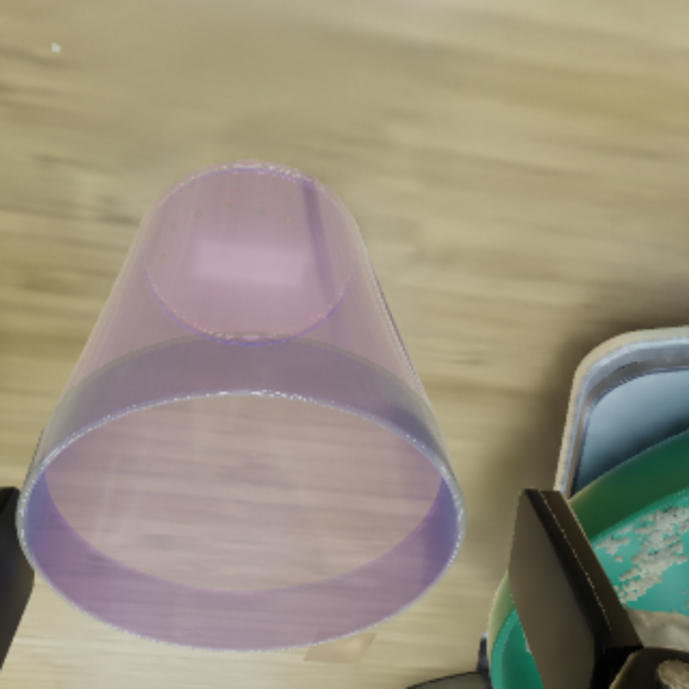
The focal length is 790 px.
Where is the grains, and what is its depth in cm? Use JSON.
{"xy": [662, 522], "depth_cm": 22.4}
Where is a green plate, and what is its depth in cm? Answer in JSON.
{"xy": [664, 485], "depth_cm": 18.4}
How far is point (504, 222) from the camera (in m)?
0.190
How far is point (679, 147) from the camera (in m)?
0.178
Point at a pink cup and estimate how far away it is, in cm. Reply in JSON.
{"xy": [237, 496], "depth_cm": 18.0}
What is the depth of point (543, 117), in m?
0.172
